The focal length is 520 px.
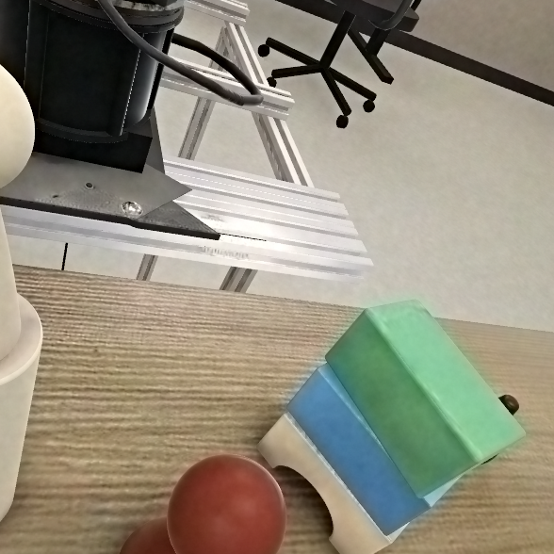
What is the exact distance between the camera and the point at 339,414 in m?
0.18

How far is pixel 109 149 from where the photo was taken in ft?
0.96

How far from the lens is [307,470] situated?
0.663 ft

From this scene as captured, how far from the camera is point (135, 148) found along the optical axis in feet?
0.98

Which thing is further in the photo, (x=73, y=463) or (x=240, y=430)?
(x=240, y=430)

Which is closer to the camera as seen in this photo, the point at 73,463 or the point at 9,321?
the point at 9,321

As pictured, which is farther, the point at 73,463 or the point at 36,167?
the point at 36,167

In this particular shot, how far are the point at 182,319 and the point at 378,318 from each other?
11.3cm

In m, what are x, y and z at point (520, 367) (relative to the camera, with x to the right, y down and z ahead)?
(0.159, 0.061, 0.350)

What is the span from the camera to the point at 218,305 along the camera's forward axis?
270 millimetres

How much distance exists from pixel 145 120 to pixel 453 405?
0.772ft

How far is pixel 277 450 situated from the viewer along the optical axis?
21.1 centimetres

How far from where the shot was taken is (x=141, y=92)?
283 millimetres

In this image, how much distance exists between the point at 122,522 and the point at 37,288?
11.2 centimetres

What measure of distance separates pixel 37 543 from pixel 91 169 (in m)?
0.20

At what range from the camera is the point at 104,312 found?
0.772ft

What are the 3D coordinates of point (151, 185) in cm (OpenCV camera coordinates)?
(-7.5, -5.4, 30.7)

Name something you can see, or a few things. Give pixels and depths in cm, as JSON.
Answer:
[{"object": "green rectangular block", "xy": [448, 437], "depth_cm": 15.5}, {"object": "blue rectangular block", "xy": [328, 418], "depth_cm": 18.9}, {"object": "cream block", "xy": [356, 532], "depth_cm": 19.3}]
